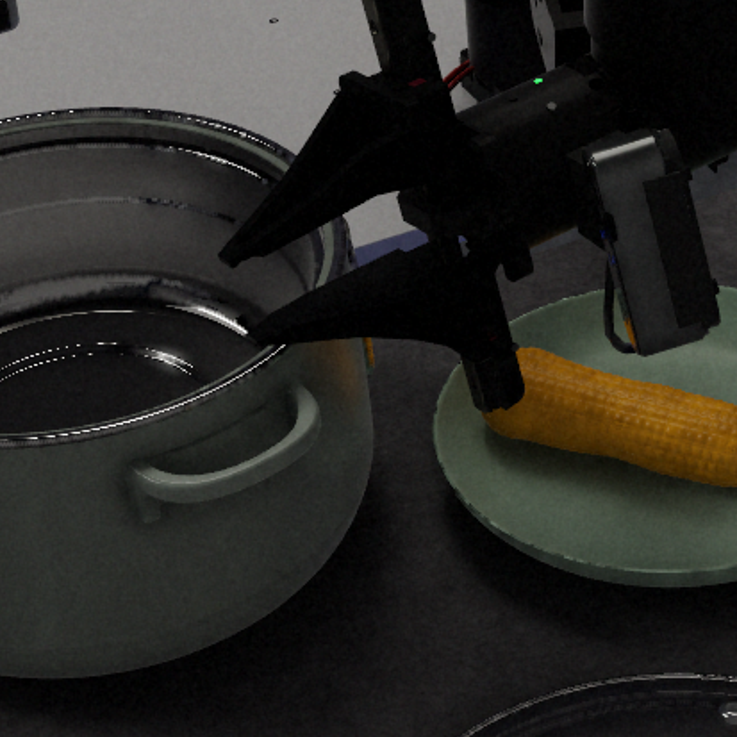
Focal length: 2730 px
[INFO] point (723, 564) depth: 111.3 centimetres
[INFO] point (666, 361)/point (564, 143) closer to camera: point (564, 143)
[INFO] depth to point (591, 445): 116.3 centimetres
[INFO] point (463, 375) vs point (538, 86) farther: point (463, 375)
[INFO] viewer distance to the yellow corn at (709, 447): 113.6 centimetres
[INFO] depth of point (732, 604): 110.2 centimetres
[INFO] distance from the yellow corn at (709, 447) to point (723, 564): 5.2 centimetres
